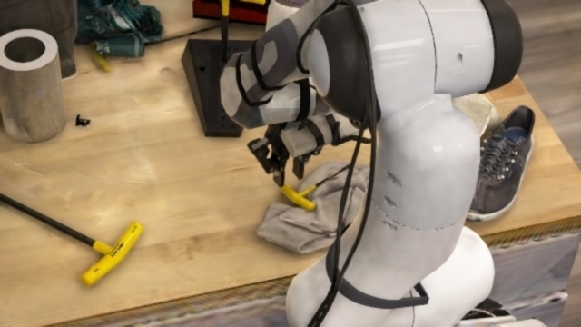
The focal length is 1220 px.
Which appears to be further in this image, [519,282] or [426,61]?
[519,282]

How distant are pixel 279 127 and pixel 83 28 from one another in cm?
55.4

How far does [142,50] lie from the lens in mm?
2096

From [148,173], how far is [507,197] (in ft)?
1.833

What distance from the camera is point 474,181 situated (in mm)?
1220

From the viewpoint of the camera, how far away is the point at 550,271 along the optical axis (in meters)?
1.971

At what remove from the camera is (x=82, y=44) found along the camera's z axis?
6.930 ft

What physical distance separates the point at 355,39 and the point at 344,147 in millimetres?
809

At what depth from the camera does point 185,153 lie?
1.942 meters

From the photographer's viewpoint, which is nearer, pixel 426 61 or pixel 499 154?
pixel 426 61

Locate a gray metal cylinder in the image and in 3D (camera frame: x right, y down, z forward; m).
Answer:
(19, 65), at (-0.411, -0.148, 1.843)

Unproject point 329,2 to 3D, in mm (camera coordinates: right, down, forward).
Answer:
(43, -174, 1310)

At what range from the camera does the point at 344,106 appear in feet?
3.893

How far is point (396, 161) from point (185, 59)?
3.089 feet

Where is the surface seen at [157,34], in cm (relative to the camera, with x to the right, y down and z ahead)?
(-23.2, -22.4, 211.8)

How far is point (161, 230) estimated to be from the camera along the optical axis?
1.823 meters

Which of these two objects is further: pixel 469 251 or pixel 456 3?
pixel 469 251

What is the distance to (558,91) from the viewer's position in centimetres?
339.3
